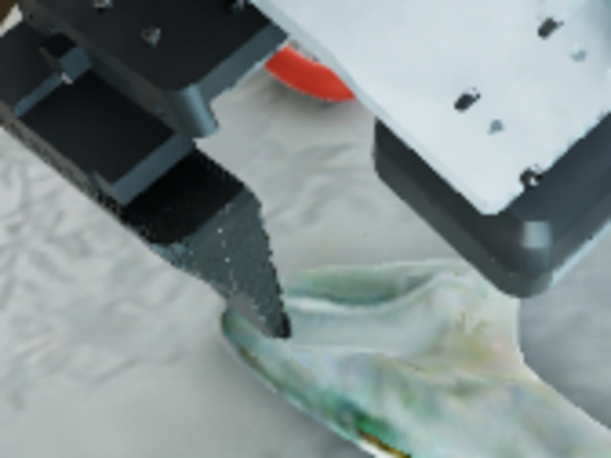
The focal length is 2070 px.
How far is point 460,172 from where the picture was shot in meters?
0.34

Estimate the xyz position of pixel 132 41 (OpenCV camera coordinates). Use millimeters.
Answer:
(-32, -34, 380)

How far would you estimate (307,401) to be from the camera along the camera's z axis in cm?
49.0

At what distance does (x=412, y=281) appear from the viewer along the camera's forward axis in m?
0.50

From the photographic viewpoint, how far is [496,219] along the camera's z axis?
347 mm

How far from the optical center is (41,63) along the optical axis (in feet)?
1.34

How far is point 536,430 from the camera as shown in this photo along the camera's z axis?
46.0 centimetres

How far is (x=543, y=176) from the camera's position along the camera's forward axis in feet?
1.14

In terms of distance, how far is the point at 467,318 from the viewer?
48.3cm

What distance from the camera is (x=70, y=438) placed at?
506mm
